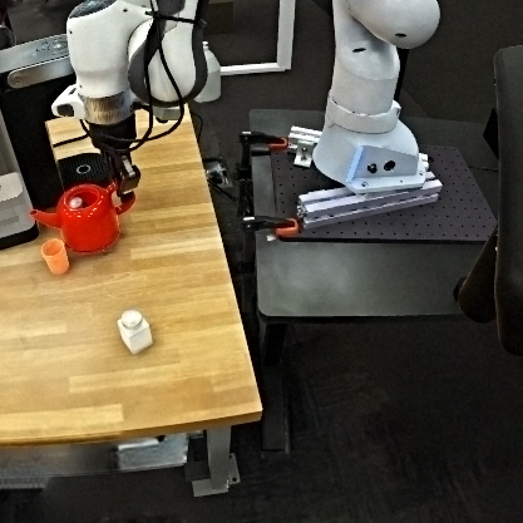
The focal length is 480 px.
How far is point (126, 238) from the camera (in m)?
0.859
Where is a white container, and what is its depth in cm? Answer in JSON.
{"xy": [136, 326], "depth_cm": 65.4}
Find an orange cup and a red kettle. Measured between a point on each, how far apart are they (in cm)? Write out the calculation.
Orange cup: pixel (52, 253), depth: about 80.8 cm
Red kettle: pixel (92, 221), depth: about 77.8 cm
Gap across the image: about 9.7 cm
Depth gap = 80.8 - 77.8 = 3.0 cm
Distance = sqrt(gap across the image^2 + depth gap^2) = sqrt(9.7^2 + 3.0^2) = 10.2 cm
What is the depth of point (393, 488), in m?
1.168
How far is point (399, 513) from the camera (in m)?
1.113
